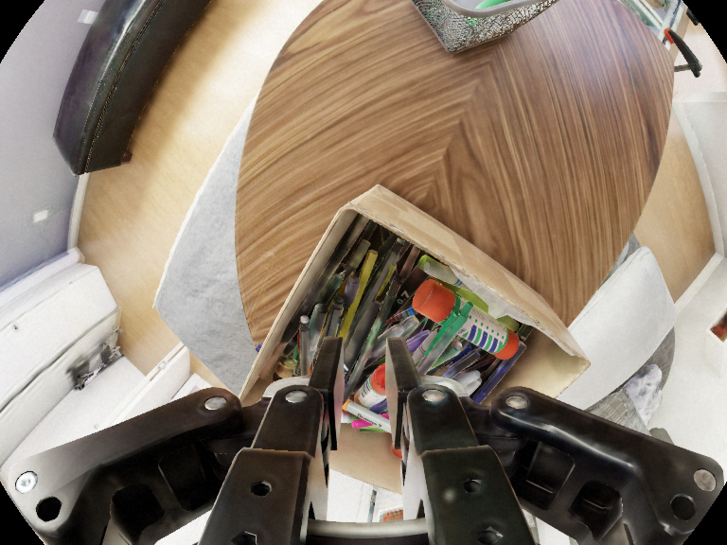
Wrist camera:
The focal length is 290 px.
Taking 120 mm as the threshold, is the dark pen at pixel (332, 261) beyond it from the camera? yep
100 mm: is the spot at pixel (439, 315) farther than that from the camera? yep
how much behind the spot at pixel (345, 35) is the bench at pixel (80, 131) 593 mm
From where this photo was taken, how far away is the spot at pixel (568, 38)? 153 mm
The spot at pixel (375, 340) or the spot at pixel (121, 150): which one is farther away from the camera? the spot at pixel (121, 150)
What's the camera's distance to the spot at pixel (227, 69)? 1023 mm
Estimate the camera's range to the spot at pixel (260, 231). 274 mm
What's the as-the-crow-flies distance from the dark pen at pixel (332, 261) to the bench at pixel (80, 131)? 1597 mm
